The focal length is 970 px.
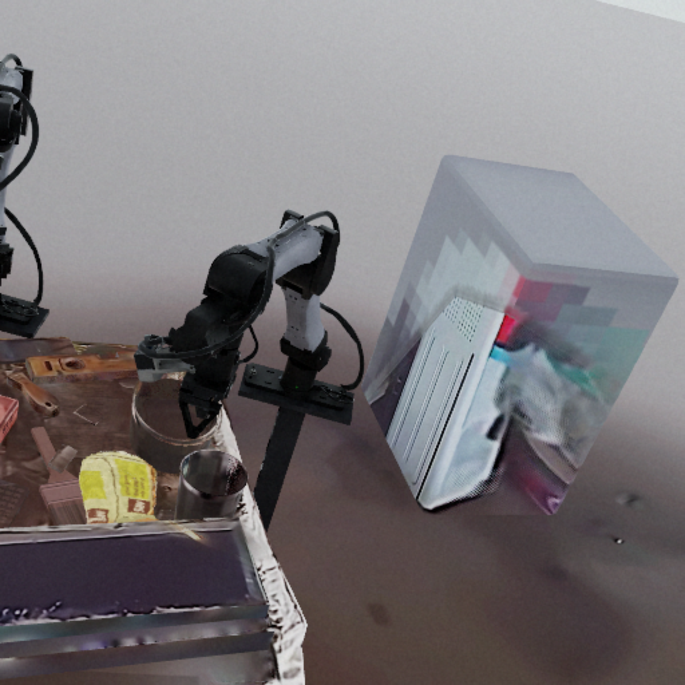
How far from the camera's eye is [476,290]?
2.553 meters

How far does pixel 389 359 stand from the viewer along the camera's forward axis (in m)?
3.021

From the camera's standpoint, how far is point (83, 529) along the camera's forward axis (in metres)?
1.361

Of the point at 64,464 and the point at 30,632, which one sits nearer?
the point at 30,632

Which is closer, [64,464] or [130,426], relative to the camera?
[64,464]

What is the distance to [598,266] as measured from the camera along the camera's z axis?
2.408 meters

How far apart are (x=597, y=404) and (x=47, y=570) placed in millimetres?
1792

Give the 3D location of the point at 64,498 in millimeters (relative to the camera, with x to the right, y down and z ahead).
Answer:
(-427, 240, 1487)

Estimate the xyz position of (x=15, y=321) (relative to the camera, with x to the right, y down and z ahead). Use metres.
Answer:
(-0.615, -0.039, 1.818)

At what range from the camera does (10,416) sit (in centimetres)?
157.5

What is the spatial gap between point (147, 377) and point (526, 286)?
1.212 metres

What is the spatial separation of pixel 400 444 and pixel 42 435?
1493mm

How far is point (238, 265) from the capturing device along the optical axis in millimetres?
1332

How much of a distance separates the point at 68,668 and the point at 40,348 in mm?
709

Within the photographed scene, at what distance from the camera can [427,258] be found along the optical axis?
282.7 centimetres

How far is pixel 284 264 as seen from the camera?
1433 millimetres
